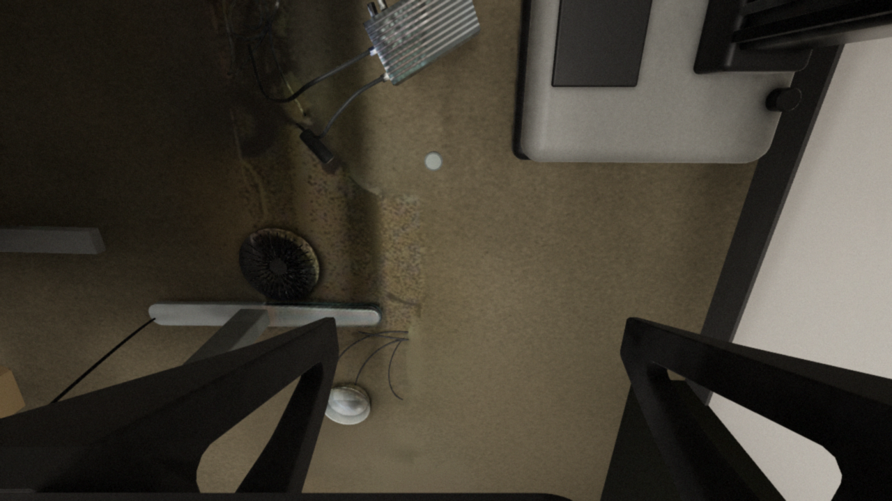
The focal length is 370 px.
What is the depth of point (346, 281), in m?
1.04
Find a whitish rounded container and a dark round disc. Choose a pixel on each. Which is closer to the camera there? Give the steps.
Whitish rounded container: pixel (345, 399), depth ≈ 120.1 cm
Dark round disc: pixel (288, 256), depth ≈ 99.3 cm
Comparison: 99.3 < 120.1
Answer: dark round disc
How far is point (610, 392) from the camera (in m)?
1.16
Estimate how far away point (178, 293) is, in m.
1.07
